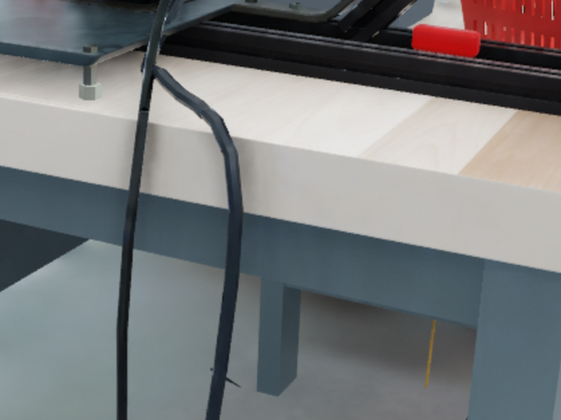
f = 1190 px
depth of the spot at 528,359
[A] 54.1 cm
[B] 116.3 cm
[A]
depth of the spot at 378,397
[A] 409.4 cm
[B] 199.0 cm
[B]
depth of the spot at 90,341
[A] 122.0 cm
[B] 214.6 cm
[B]
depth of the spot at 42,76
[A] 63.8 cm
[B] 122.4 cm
[A]
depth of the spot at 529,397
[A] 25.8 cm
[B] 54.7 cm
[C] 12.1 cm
[B]
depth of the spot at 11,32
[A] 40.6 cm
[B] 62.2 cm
[B]
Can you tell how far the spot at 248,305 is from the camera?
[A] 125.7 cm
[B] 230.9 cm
[B]
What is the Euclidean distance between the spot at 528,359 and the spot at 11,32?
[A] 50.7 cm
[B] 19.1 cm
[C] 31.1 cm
[C]
